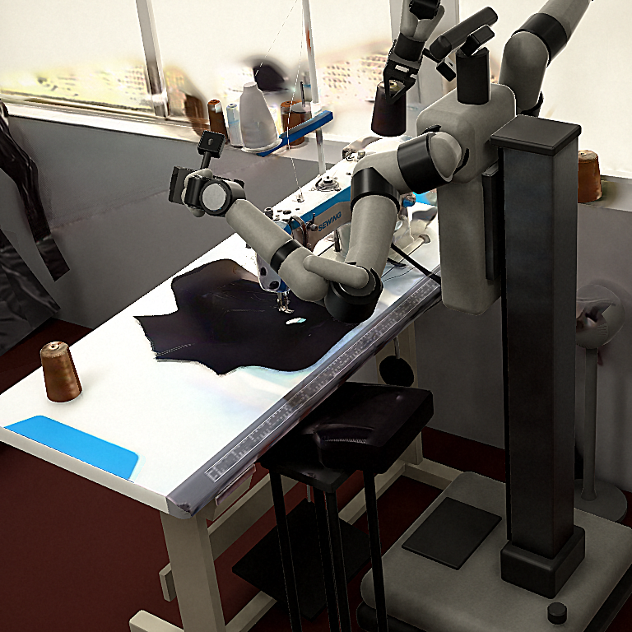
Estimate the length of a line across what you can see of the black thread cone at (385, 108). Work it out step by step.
Physical size ~ 6.9 cm
Edge pixels: (373, 107), (406, 112)
Size in the image = sqrt((406 - 373)**2 + (112 - 107)**2) = 33 px
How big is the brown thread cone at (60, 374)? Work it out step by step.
Physical size ~ 11.7 cm
Edge pixels: (54, 341), (66, 401)
Size in the image = sqrt((66 - 54)**2 + (401 - 341)**2) = 61 px
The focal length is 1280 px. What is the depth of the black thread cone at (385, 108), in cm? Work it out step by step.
Distance from the camera = focal length * physical size / size in the image = 1280 * 6.9 / 33 = 267.6 cm
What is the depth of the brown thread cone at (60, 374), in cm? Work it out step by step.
Distance from the camera = focal length * physical size / size in the image = 1280 * 11.7 / 61 = 245.5 cm
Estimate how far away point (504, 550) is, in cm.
272.7
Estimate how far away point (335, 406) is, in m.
2.491
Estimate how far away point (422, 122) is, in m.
2.281
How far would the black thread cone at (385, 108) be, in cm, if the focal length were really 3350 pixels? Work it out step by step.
Distance from the camera = focal length * physical size / size in the image = 3350 * 6.9 / 33 = 700.5 cm
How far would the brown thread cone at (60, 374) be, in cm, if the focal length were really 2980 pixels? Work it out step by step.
Distance from the camera = focal length * physical size / size in the image = 2980 * 11.7 / 61 = 571.6 cm
